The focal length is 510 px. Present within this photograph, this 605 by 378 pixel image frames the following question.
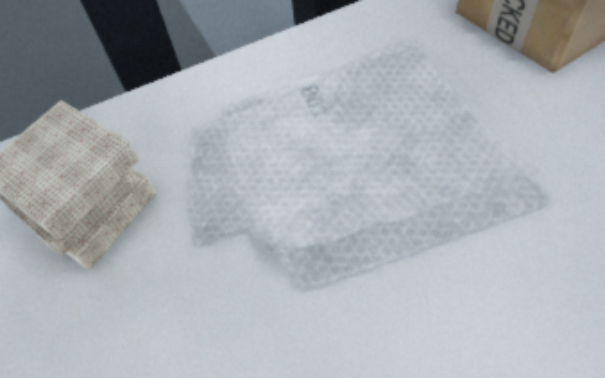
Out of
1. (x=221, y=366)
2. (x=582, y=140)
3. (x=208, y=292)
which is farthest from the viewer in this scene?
(x=582, y=140)

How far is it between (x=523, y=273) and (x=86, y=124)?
0.405 metres

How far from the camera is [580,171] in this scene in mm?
508

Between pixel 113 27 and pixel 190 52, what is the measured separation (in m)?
0.806

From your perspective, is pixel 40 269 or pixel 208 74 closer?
pixel 40 269

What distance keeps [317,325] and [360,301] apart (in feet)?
0.136

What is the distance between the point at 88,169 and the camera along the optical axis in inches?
17.08

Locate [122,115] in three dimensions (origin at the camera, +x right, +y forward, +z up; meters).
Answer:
(-0.218, 0.594, 0.089)

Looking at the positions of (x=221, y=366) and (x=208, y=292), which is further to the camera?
(x=208, y=292)

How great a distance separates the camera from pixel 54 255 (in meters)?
0.497

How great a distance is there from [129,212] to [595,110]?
1.559ft

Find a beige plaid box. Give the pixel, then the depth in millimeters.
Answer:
(68, 147), 449 millimeters

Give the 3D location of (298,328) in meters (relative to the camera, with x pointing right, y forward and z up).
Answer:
(-0.006, 0.444, -0.114)

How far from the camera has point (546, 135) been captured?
53.3 centimetres

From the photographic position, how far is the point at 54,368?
0.437 metres

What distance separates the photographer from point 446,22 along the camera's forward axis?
63.5 centimetres

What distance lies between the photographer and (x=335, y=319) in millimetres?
446

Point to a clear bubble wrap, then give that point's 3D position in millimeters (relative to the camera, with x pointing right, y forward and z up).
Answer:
[317, 140], at (13, 537, 52)

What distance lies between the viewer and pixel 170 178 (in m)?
0.538
